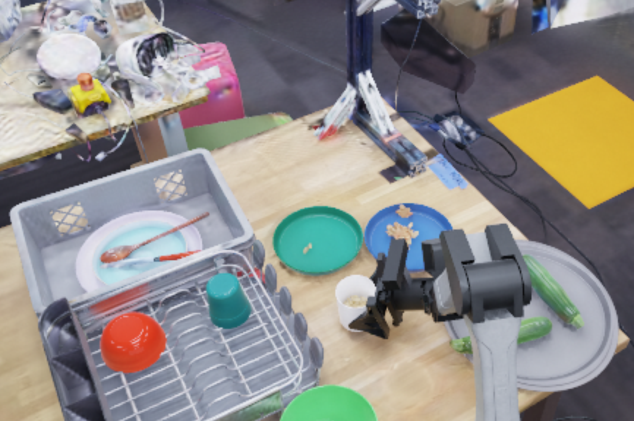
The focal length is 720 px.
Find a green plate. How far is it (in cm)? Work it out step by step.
Location: (305, 230)
Edges: (272, 241), (363, 241)
Apparent size = 363 - 272 = 91 px
Real size ≈ 18.6 cm
Distance from the camera = focal length · real size / apparent size = 720 · 18.6 / 91 = 147.2 cm
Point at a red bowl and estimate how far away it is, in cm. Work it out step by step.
Location: (133, 353)
Edges: (99, 342), (166, 342)
Apparent size = 166 - 99 = 67 px
Real size ≈ 10.8 cm
Distance from the camera = focal length · real size / apparent size = 720 · 10.8 / 67 = 116.1 cm
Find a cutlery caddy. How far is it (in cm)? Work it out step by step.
Location: (68, 364)
Edges: (55, 391), (99, 376)
Apparent size = √((99 - 55)² + (391 - 376)²) = 46 px
Real size ≈ 6.8 cm
Distance from the camera = focal length · real size / apparent size = 720 · 6.8 / 46 = 106.4 cm
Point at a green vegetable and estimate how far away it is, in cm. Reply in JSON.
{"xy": [543, 282], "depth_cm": 137.9}
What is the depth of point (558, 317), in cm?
137.1
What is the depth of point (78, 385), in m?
1.19
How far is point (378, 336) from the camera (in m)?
1.28
